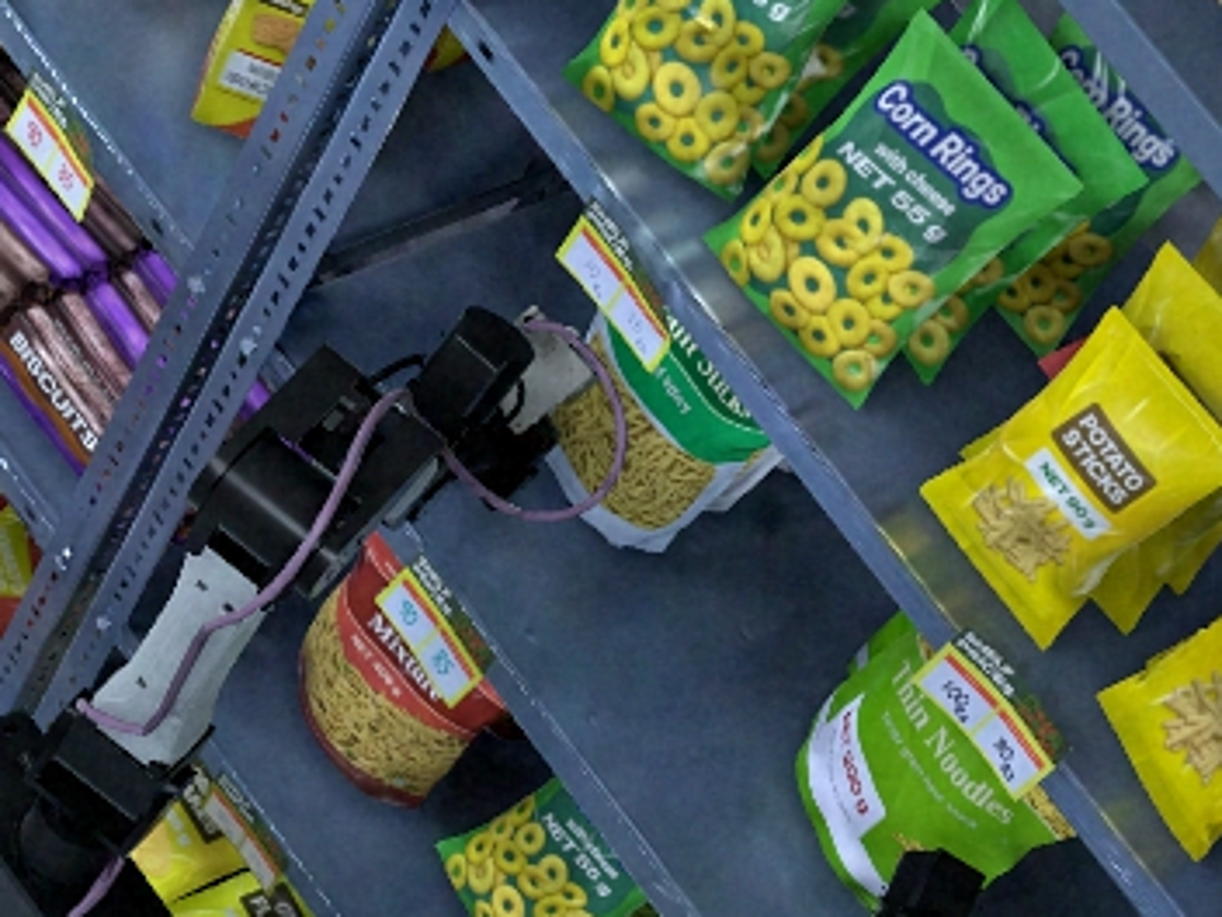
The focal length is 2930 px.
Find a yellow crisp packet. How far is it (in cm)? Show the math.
Position in the image: (1057, 460)
Edge pixels: (1020, 410), (1135, 541)
Span in pixels = √((1135 - 1020)² + (541 - 410)²) = 174 px
Actual span ≈ 10.5 cm
Distance = focal length × actual span / span in pixels = 2930 × 10.5 / 174 = 176.8 cm
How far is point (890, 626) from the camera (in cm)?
219.2
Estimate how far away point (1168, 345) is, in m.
1.771
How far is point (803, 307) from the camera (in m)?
1.818
